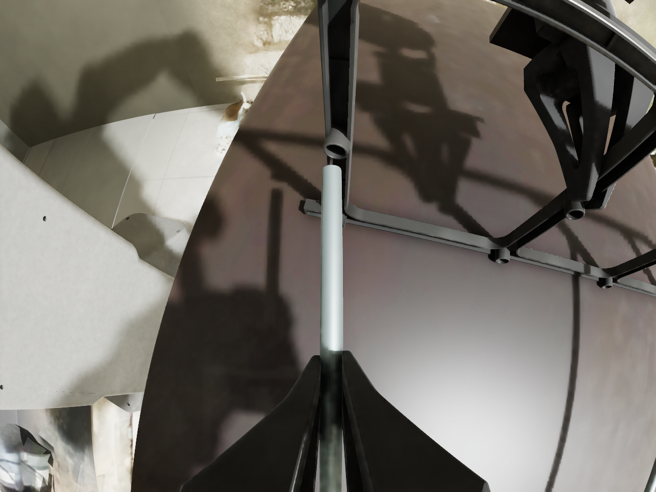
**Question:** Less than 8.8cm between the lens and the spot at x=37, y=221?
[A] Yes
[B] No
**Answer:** [B]

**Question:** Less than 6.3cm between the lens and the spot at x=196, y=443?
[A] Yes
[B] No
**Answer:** [B]

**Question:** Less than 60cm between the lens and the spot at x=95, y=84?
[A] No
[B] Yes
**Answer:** [A]

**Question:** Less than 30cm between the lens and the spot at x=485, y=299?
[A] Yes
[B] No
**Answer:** [A]

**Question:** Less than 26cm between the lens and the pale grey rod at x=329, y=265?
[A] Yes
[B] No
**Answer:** [A]

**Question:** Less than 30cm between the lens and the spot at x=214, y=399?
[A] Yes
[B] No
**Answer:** [A]

